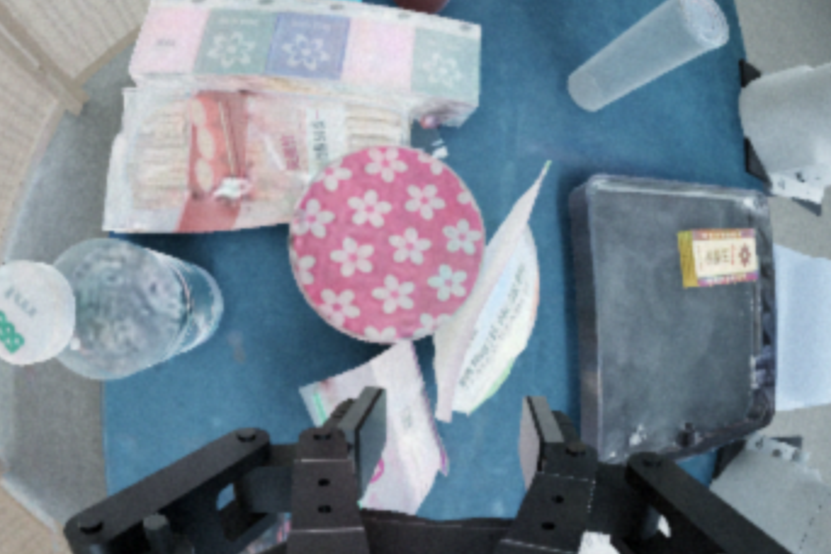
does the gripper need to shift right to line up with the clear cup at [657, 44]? yes
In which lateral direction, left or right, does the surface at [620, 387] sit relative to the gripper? right
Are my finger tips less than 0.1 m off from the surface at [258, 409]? no
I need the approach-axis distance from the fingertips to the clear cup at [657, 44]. roughly 0.187 m
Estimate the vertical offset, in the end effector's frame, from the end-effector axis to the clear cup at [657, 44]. up 0.203 m
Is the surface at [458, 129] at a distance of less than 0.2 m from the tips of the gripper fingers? no
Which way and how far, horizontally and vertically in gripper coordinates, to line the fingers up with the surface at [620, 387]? right 0.147 m, then down 0.088 m
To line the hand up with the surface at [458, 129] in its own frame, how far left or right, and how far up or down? left 0.008 m, then up 0.143 m
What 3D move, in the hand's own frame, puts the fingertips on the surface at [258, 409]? left 0.154 m, then down 0.072 m, then forward 0.162 m
